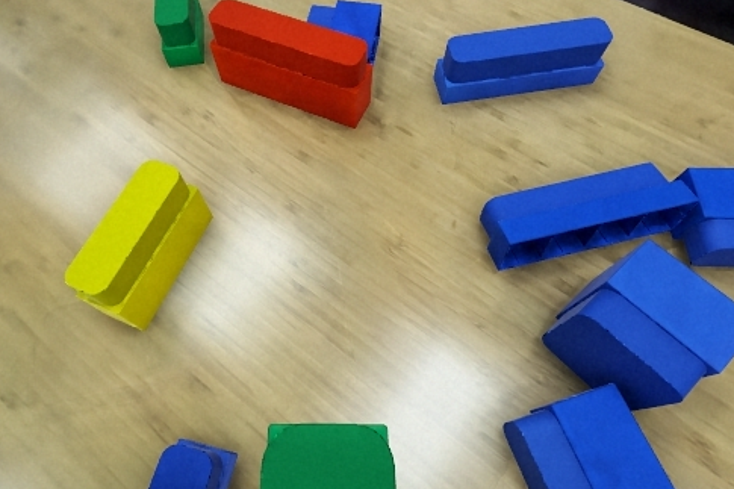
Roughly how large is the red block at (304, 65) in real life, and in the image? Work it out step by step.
Real size ≈ 12.6 cm
Edge pixels: (213, 35), (370, 87)
Size in pixels = sqrt((370 - 213)^2 + (87 - 35)^2) = 165 px
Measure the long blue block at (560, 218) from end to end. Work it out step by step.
Real size ≈ 13.0 cm
Edge pixels: (488, 236), (688, 188)
Size in pixels = sqrt((688 - 488)^2 + (236 - 188)^2) = 206 px
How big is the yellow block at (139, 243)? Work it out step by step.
Real size ≈ 9.4 cm
Edge pixels: (100, 310), (181, 174)
Size in pixels = sqrt((181 - 100)^2 + (310 - 174)^2) = 158 px
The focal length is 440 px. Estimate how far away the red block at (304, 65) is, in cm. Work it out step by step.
Depth = focal length * real size / size in pixels = 440 * 12.6 / 165 = 33.6 cm
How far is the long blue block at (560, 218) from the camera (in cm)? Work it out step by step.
Depth = focal length * real size / size in pixels = 440 * 13.0 / 206 = 27.8 cm
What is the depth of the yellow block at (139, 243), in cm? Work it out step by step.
Depth = focal length * real size / size in pixels = 440 * 9.4 / 158 = 26.2 cm
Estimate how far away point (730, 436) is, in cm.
25.6
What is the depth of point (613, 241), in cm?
30.3
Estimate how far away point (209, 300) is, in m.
0.302
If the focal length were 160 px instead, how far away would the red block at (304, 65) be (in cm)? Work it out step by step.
Depth = focal length * real size / size in pixels = 160 * 12.6 / 165 = 12.2 cm
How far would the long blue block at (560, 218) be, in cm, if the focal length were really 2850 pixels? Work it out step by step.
Depth = focal length * real size / size in pixels = 2850 * 13.0 / 206 = 179.9 cm
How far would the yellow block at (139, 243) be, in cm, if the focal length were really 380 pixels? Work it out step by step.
Depth = focal length * real size / size in pixels = 380 * 9.4 / 158 = 22.6 cm
